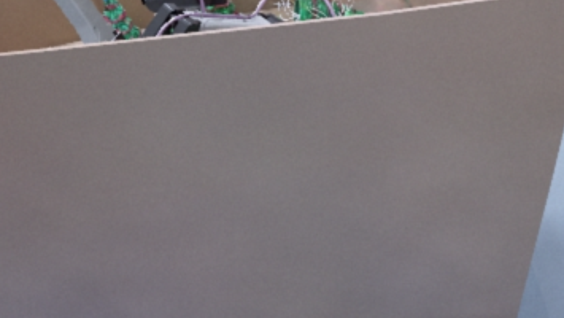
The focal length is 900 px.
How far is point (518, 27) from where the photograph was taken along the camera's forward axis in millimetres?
1086

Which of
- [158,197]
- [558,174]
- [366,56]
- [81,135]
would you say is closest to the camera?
[366,56]

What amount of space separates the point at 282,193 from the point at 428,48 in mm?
314

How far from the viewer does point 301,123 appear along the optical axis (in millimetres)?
1189

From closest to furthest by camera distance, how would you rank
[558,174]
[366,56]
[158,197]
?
[366,56] → [158,197] → [558,174]

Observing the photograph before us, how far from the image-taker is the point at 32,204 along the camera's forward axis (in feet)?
4.288

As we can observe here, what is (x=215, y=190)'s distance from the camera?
1.281 metres

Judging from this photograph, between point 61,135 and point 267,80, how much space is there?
292mm

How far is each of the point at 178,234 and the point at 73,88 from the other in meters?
0.304

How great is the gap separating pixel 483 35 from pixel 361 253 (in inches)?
16.76

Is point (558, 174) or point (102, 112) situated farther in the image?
point (558, 174)

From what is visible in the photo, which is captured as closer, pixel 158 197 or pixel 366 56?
pixel 366 56

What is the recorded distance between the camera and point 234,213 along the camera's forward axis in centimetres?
131.5

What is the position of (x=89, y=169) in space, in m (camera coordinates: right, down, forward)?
(-0.265, 0.015, 1.253)

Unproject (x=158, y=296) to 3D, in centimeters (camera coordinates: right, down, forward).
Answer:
(-20.1, 22.3, 145.5)

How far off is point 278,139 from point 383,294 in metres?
0.379

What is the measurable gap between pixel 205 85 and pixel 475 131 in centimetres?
36.5

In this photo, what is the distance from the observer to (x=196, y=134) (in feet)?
3.950

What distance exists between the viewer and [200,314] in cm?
148.9

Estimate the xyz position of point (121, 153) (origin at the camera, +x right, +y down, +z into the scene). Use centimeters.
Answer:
(-21.7, -0.7, 123.0)

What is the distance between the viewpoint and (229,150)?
1226 mm

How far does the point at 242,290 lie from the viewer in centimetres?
144.3
